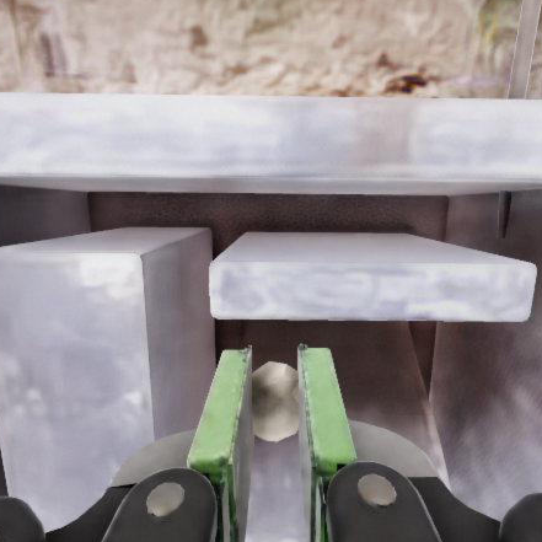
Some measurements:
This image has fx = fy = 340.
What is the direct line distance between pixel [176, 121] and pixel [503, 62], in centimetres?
About 20.2 cm.
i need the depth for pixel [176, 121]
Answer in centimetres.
That's 8.6 cm.
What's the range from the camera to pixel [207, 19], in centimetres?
19.0 cm.
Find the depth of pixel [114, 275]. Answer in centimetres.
Depth: 9.4 cm.
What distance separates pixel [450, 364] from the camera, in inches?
Estimated at 7.1 in.
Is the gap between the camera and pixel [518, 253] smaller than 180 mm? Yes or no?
yes
